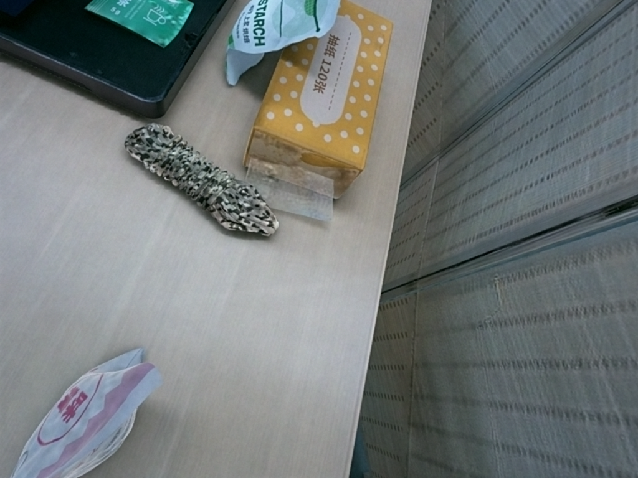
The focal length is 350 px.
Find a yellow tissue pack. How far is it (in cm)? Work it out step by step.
Position in the image: (342, 98)
Edges: (266, 93), (374, 120)
Apparent size = √((374 - 266)² + (120 - 93)²) = 111 px
Real size ≈ 12.9 cm
Distance from the camera = focal length · real size / apparent size = 350 · 12.9 / 111 = 40.7 cm
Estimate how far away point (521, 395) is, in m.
0.543
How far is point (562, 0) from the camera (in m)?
0.700
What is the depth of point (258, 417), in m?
0.351
